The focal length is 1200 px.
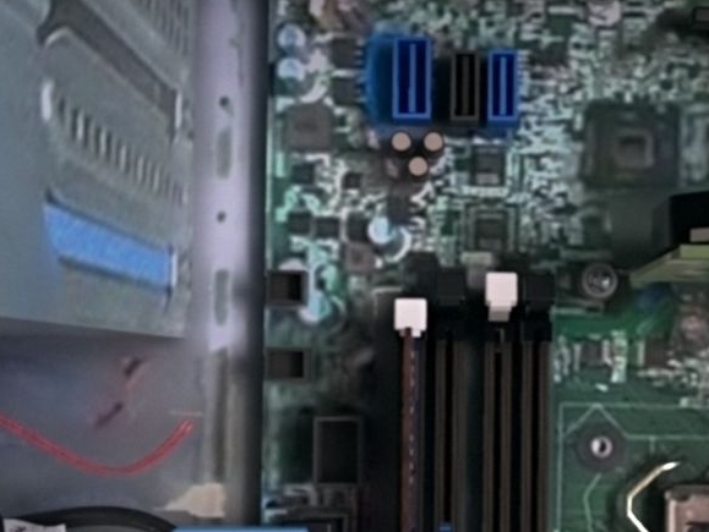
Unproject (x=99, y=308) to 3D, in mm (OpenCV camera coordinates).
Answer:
(-46, 8, 223)

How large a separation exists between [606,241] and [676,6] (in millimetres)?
59

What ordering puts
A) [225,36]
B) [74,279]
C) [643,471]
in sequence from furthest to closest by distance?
[225,36] → [643,471] → [74,279]

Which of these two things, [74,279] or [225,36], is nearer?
[74,279]

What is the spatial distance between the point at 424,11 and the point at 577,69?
0.039m

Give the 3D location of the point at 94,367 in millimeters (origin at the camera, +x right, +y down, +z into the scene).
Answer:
(-64, 25, 301)

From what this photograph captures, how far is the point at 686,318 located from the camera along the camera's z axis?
0.282 m

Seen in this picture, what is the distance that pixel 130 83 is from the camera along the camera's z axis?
24.5 cm

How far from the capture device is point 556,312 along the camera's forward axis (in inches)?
11.20

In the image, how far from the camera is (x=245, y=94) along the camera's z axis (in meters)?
0.304

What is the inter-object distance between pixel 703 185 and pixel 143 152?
13.0cm

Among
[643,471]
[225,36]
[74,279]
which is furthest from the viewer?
[225,36]

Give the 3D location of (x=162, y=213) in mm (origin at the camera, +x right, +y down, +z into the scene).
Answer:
(-42, -11, 271)

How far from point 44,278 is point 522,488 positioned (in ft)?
0.423

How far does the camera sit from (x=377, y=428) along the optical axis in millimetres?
285

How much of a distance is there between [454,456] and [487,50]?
9.8 cm

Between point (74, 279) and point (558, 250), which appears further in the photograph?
point (558, 250)

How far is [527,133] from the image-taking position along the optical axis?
289 mm

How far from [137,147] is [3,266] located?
78 mm

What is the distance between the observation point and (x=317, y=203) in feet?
0.955

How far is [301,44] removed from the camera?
29.5 cm

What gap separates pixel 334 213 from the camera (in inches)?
11.44
